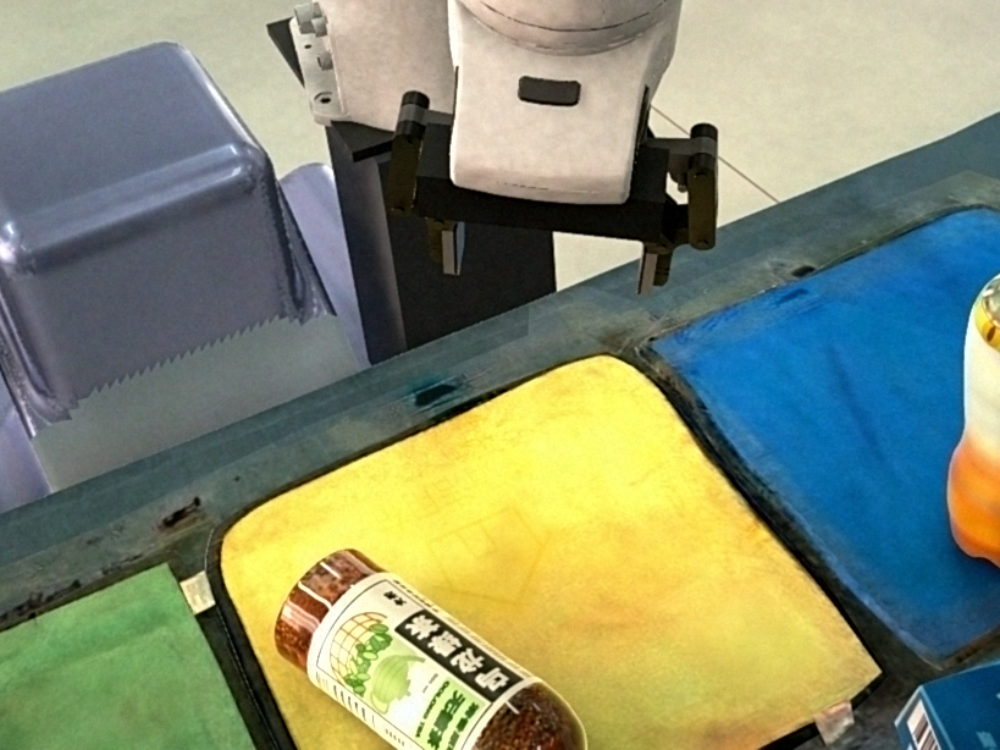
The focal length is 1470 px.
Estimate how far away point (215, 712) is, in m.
0.753
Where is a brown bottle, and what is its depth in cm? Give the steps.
Pixel: (473, 687)
Endpoints: (387, 741), (468, 629)
Size in pixels = √((468 - 387)² + (741 - 629)²) = 138 px
Physical size ≈ 6.4 cm
Depth = focal length · physical size / size in pixels = 1470 · 6.4 / 138 = 68.2 cm
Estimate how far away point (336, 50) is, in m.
1.090
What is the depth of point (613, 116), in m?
0.512
